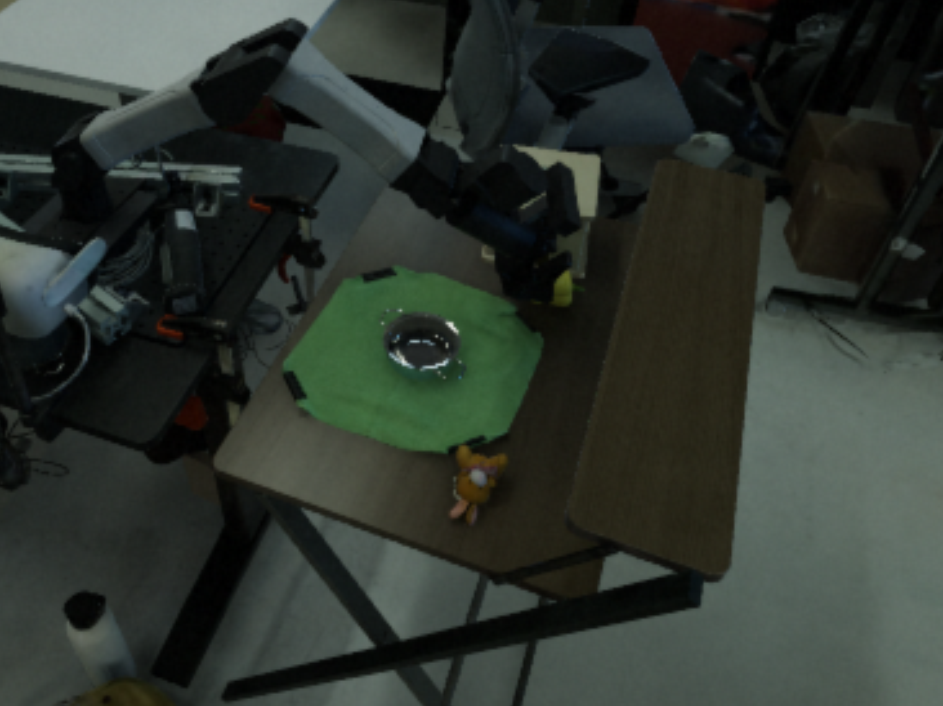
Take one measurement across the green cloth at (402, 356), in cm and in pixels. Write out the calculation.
True size ≈ 29.9 cm
Edge pixels: (311, 322), (523, 401)
Apparent size = √((523 - 311)² + (401 - 322)²) = 226 px
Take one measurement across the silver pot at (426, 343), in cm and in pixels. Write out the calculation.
True size ≈ 10.2 cm
Edge pixels: (383, 347), (461, 341)
Apparent size = √((461 - 383)² + (347 - 341)²) = 78 px
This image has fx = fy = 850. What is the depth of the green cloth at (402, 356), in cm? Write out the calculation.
Depth = focal length × true size / apparent size = 850 × 29.9 / 226 = 112.5 cm
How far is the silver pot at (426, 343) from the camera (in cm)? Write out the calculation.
Depth = focal length × true size / apparent size = 850 × 10.2 / 78 = 111.2 cm
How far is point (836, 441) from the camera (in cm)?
184.6
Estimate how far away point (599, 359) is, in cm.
110.7
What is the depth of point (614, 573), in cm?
162.8
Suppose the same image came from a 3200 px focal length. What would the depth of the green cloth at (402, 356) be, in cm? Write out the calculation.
Depth = focal length × true size / apparent size = 3200 × 29.9 / 226 = 423.4 cm
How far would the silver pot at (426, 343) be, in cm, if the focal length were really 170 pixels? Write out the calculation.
Depth = focal length × true size / apparent size = 170 × 10.2 / 78 = 22.2 cm
